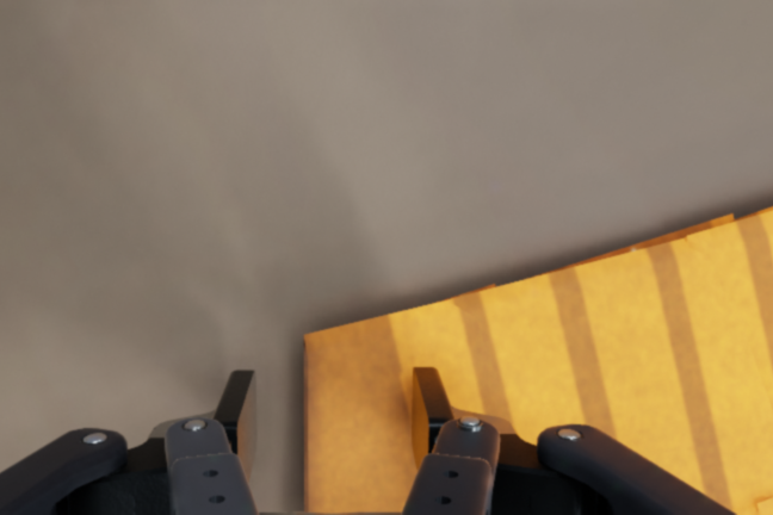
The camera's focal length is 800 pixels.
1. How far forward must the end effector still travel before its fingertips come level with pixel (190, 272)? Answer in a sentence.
The approach-axis offset between the TCP and pixel (190, 272) is 1.4 cm.
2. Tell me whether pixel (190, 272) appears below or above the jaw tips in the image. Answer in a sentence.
Pixel (190, 272) appears above the jaw tips in the image.
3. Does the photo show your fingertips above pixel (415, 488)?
Yes.
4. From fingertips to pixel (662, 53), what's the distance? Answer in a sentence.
From the fingertips, the distance to pixel (662, 53) comes to 12.5 cm.
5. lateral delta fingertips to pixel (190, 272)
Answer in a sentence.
To be in line with pixel (190, 272), the fingertips should slide 3.9 cm to the left.
